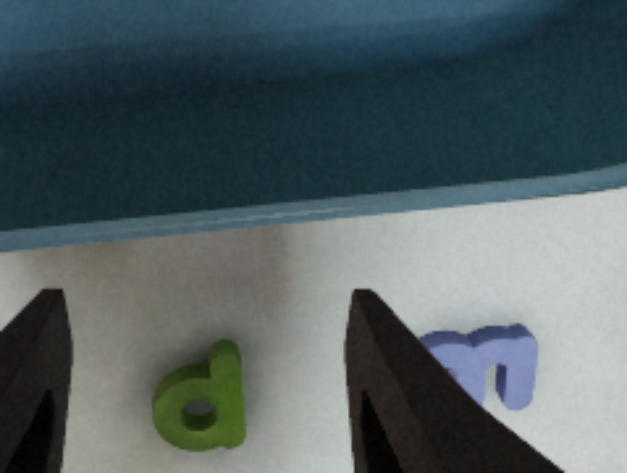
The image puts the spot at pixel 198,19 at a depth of 0.172 meters.
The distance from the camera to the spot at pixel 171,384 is 0.210 meters.
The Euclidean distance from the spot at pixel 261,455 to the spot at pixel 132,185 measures 0.121 meters.
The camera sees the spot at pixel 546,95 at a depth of 0.162 meters.
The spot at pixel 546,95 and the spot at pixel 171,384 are 0.118 meters apart.
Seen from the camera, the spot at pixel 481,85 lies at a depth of 0.168 meters.
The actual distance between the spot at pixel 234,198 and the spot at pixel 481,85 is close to 0.063 meters.
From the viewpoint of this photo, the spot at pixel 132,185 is 0.139 meters away.
